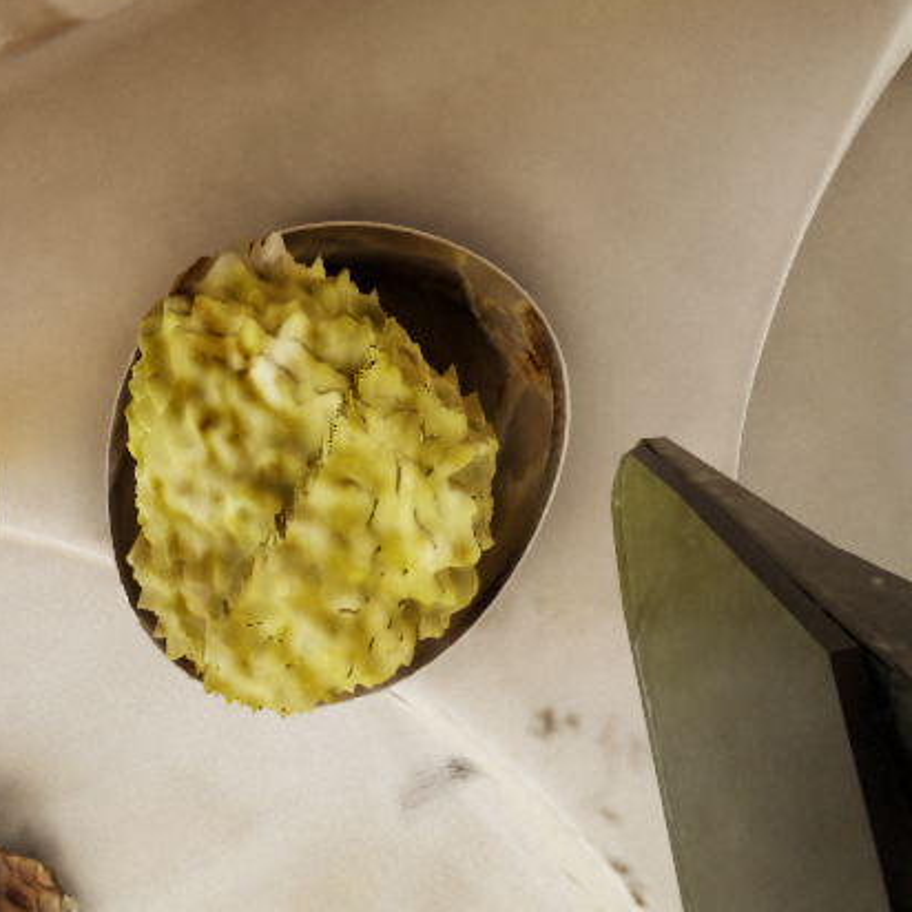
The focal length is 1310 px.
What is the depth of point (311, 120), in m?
0.26
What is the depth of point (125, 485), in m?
0.25
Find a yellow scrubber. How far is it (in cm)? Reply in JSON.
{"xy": [246, 408], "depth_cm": 21.5}
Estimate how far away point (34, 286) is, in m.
0.26
